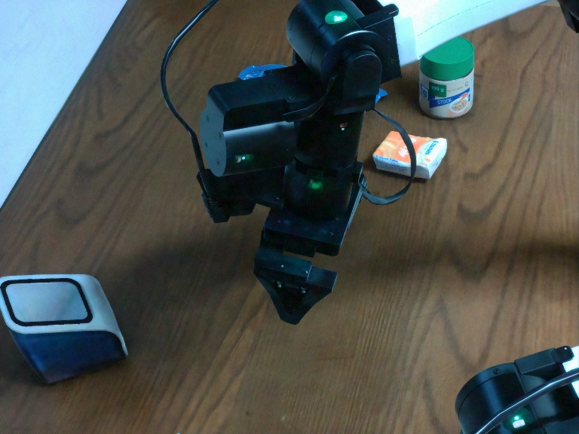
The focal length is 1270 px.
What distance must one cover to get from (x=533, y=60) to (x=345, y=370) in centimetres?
60.5

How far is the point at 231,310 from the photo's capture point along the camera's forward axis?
1356mm

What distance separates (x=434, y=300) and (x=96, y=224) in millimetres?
408

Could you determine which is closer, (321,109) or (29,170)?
(321,109)

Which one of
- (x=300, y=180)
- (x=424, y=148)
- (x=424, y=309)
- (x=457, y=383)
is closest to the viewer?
(x=300, y=180)

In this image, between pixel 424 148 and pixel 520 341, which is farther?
pixel 424 148

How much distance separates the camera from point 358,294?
1.362m

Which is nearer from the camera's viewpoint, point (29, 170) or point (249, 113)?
point (249, 113)

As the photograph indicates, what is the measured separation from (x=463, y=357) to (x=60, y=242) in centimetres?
48.5

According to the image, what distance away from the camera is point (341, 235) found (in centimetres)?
104.8

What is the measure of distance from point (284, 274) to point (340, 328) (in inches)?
11.65

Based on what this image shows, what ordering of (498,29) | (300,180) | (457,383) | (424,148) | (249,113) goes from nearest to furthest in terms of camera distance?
(249,113) → (300,180) → (457,383) → (424,148) → (498,29)

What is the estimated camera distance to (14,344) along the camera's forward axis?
1.336 meters

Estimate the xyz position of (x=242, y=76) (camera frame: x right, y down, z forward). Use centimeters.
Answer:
(-6.1, -18.2, 164.7)

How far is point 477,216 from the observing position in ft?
4.755

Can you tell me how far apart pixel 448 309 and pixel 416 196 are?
19.1 centimetres

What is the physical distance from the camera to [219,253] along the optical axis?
4.684 feet

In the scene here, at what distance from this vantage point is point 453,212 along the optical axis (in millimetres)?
1457

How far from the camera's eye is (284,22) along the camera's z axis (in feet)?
5.896

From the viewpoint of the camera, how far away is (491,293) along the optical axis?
135.2 cm

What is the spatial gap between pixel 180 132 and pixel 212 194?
56.0 cm

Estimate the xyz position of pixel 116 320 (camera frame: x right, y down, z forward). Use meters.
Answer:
(-0.184, 0.110, 1.355)

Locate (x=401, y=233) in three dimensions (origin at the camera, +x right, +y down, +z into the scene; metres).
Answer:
(0.126, 0.019, 1.434)
